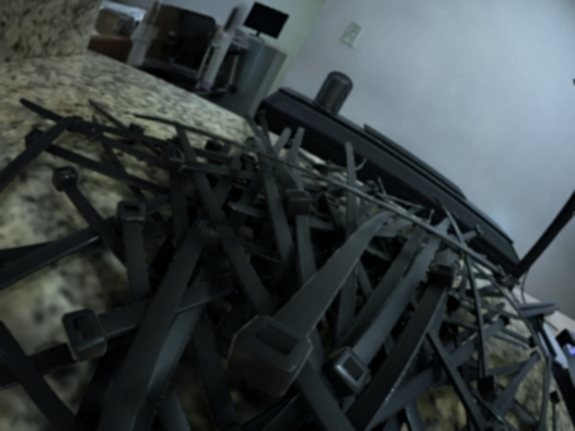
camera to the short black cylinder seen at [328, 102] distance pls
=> The depth is 1.082 m.
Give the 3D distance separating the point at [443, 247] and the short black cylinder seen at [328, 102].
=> About 1.056 m apart.
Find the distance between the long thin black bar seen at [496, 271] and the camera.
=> Looks like 0.124 m.
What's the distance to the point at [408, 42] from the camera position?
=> 1.074 m from the camera.
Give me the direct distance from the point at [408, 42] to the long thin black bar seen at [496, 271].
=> Around 1.336 m.
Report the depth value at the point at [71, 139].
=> Looks like 0.094 m.
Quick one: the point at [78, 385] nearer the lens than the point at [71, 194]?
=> yes
